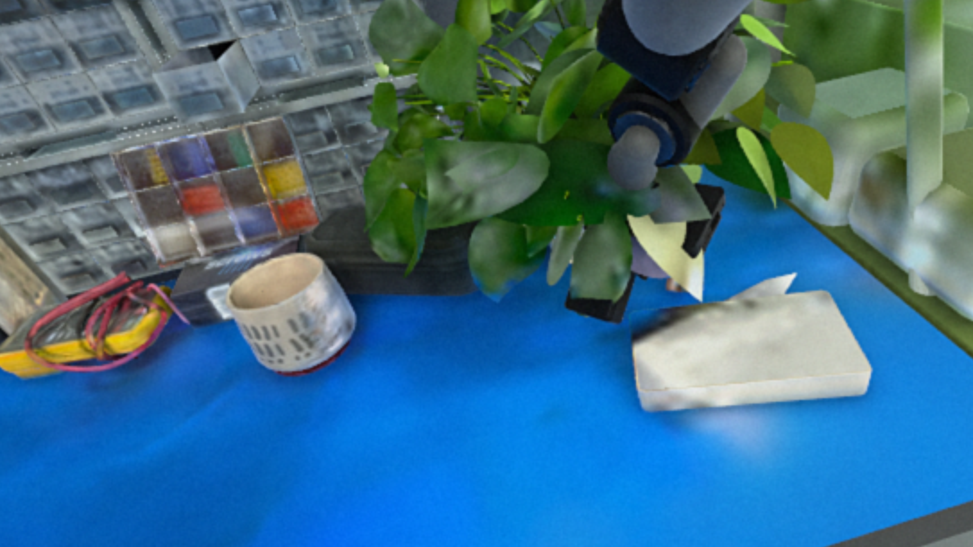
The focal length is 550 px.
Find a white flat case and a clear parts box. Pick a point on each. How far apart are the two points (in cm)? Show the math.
White flat case: at (778, 338), depth: about 46.7 cm
Clear parts box: at (180, 187), depth: about 62.7 cm
Gap across the image: about 63.8 cm
Depth gap = 62.7 - 46.7 = 16.0 cm
Total distance = sqrt(gap across the image^2 + depth gap^2) = sqrt(63.8^2 + 16.0^2) = 65.8 cm
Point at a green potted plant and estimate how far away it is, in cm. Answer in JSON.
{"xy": [572, 95], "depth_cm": 35.2}
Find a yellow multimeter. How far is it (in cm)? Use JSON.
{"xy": [43, 338], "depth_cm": 60.1}
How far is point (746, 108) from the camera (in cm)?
50.8
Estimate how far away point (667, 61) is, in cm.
28.6
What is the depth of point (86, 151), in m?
0.62
